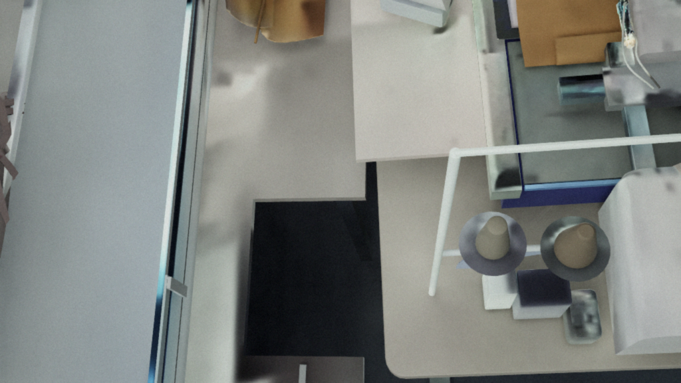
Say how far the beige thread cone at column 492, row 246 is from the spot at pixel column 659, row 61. Just about 0.58m.
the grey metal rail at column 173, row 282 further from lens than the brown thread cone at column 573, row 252 yes
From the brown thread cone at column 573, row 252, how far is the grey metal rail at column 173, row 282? I get 0.77m.
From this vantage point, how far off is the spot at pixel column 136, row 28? Somewhere near 1.76m.
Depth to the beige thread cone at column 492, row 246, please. Roughly 1.20m.
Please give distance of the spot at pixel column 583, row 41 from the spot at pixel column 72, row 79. I'd say 1.16m.
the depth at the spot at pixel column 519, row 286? Estimated at 1.40m.
